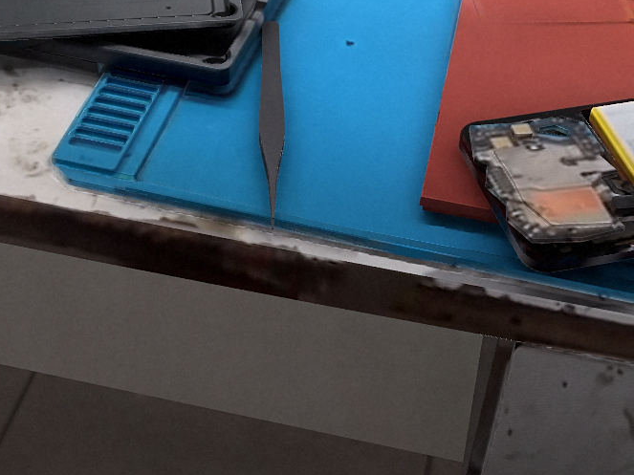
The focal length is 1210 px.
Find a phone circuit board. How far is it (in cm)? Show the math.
Location: (564, 173)
Edges: (485, 188), (617, 173)
Apparent size = sqrt((617 - 485)**2 + (188 - 173)**2) = 133 px
Real size ~ 4.7 cm
Depth = focal length * real size / apparent size = 1210 * 4.7 / 133 = 42.8 cm
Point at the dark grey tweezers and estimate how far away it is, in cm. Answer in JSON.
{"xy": [274, 111], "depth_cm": 45.7}
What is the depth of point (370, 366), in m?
1.22
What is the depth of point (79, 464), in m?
1.28
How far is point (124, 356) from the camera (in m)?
1.31
